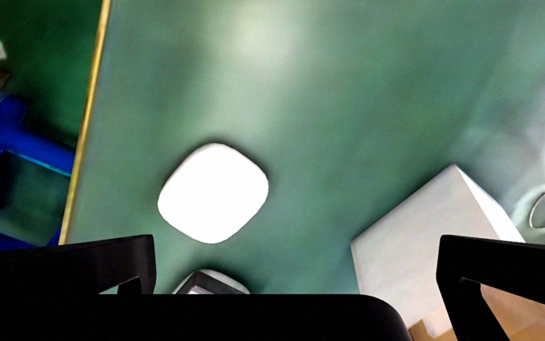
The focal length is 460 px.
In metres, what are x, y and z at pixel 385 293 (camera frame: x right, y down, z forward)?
(0.077, 0.084, 0.311)

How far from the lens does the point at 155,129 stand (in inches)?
12.70

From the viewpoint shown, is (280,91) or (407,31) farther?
(280,91)

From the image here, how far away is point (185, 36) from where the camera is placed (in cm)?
28.7

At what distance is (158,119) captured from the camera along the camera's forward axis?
31.8 cm

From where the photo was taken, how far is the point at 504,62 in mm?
294

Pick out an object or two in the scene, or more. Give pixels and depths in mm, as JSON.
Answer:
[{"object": "white rounded case", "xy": [220, 200], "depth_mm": 328}]

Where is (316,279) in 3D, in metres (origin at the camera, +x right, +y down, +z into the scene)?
(0.039, 0.096, 0.401)

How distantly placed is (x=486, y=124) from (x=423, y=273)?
114 mm

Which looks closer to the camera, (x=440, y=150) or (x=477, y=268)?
(x=477, y=268)

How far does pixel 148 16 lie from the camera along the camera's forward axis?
0.921ft

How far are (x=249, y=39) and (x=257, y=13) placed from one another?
0.017m

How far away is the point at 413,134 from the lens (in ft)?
1.060

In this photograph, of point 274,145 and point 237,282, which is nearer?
point 274,145

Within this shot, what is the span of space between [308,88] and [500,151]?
0.149m

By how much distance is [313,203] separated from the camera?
1.169 ft

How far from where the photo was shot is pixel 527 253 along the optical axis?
86 mm

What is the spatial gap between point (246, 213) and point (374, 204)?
101 millimetres
